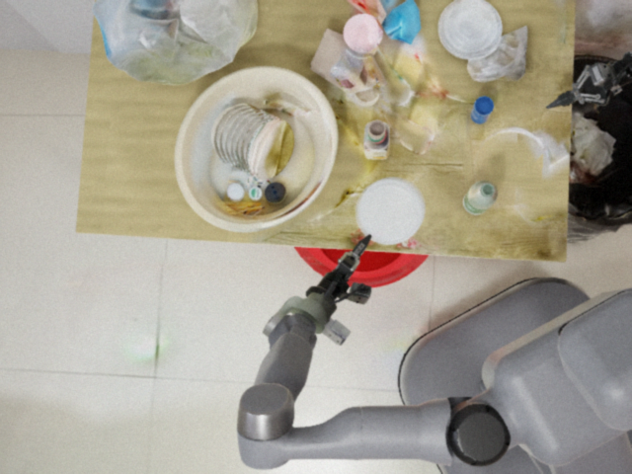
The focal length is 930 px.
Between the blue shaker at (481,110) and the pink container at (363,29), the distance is 1.0 ft.
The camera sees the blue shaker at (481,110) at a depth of 6.7 ft.
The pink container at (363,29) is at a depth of 6.7 ft.
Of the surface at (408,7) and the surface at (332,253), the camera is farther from the surface at (332,253).
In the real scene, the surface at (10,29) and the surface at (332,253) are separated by 3.7 ft, point to point.
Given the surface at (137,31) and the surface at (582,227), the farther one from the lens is the surface at (582,227).
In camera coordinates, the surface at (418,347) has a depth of 8.2 ft.
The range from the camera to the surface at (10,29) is 8.7 ft.
